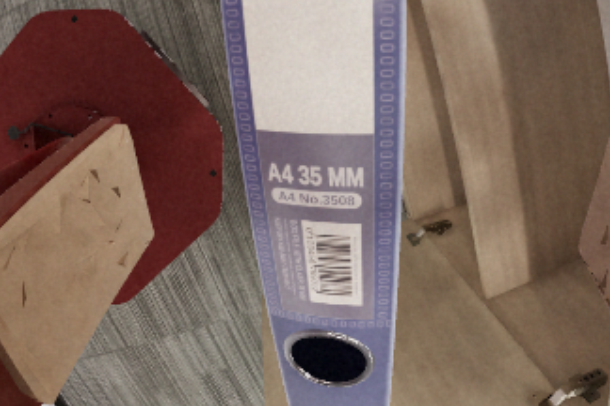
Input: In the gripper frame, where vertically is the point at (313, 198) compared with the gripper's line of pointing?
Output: 0.7 inches down
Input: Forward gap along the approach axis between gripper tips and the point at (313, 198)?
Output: Around 1.1 inches
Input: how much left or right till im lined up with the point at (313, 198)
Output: 0.5 inches to the left
